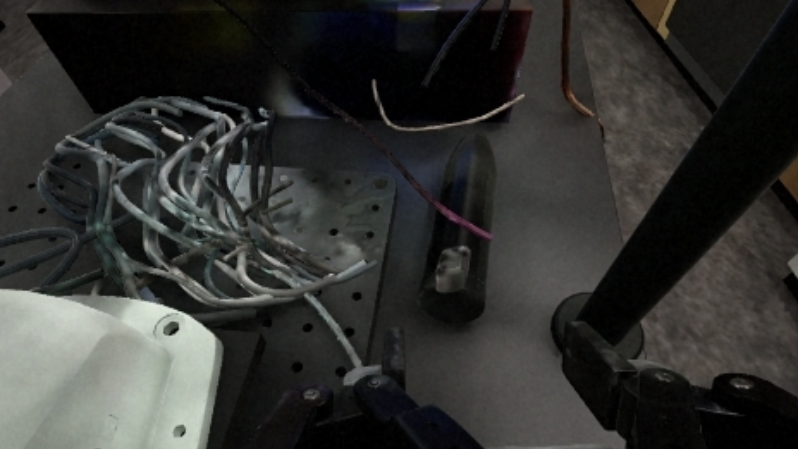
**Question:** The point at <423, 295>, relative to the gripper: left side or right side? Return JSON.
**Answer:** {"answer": "left"}

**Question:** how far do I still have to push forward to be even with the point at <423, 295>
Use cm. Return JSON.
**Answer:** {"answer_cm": 8.0}

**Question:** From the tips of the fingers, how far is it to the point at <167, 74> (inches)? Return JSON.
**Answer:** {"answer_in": 14.7}

